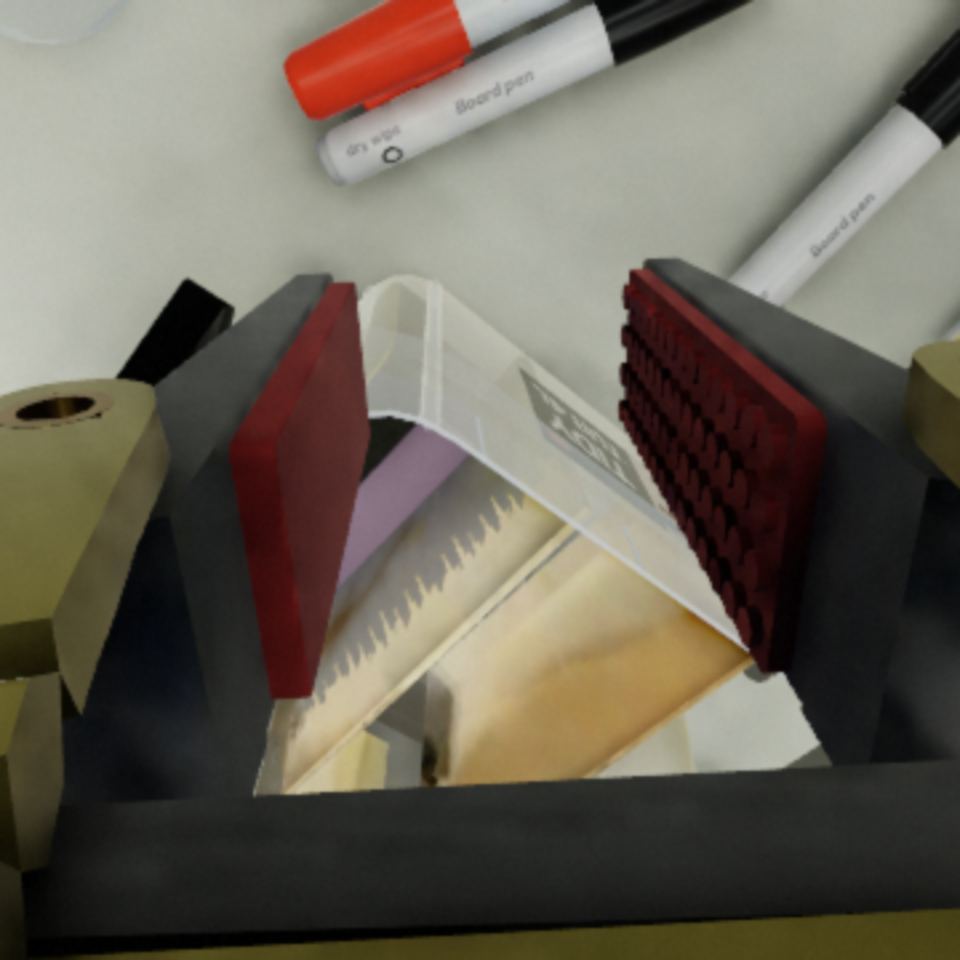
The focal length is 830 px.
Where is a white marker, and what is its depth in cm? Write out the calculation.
Pixel: (572, 54)
Edge pixels: (322, 165), (605, 32)
Size in the image = √((605 - 322)² + (165 - 32)²) = 313 px
Real size ≈ 8.5 cm
Depth = focal length · real size / size in the image = 830 · 8.5 / 313 = 22.5 cm
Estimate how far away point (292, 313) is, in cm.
8.6
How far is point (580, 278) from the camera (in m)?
0.276
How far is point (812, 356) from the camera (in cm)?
6.5
